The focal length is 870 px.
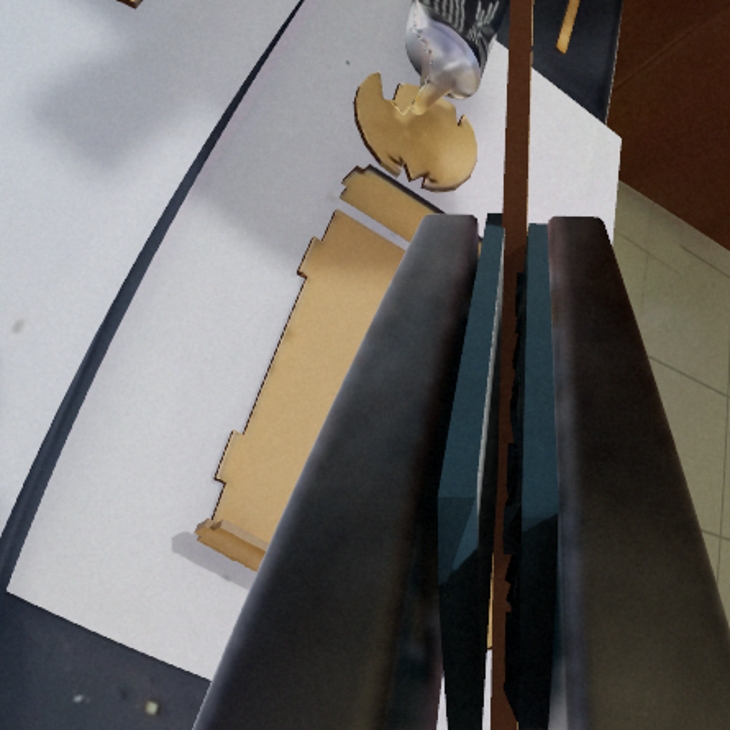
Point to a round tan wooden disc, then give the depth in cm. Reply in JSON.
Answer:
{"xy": [410, 145], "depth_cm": 32.1}

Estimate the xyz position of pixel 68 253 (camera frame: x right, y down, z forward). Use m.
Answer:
(-0.076, -0.028, 0.213)

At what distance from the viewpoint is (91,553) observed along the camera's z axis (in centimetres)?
21.9

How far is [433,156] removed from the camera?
32.5 cm

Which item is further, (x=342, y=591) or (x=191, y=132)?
(x=191, y=132)

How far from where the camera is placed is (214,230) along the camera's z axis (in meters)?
0.270

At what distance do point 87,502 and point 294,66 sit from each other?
6.86 inches

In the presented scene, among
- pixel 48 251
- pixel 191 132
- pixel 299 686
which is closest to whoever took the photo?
pixel 299 686

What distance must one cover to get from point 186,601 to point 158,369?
0.214 ft

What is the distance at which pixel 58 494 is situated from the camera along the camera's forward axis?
0.723 ft

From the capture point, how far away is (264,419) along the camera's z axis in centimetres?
25.4

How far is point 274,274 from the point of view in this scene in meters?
0.276

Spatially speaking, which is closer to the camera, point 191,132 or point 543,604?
point 543,604

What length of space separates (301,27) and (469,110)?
7.9 cm

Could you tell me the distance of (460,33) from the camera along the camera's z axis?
33.2cm

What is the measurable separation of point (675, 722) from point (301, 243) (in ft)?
0.861

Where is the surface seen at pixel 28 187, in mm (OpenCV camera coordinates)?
(-88, -45, 213)

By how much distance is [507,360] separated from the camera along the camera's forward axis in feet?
0.272
